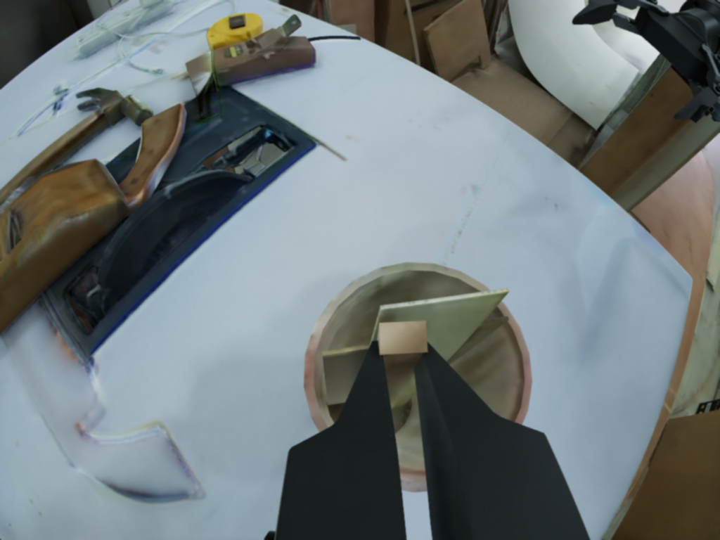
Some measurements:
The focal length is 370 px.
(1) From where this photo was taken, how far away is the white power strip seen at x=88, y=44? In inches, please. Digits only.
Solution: 13.2
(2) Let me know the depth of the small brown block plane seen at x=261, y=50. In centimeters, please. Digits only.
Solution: 30.5
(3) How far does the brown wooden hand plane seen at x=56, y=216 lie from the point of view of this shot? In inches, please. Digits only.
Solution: 7.6
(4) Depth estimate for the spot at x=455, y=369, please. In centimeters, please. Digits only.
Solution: 16.1
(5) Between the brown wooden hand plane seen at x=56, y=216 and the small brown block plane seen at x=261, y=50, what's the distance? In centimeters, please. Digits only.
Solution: 23.8
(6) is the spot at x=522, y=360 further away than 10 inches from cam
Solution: no
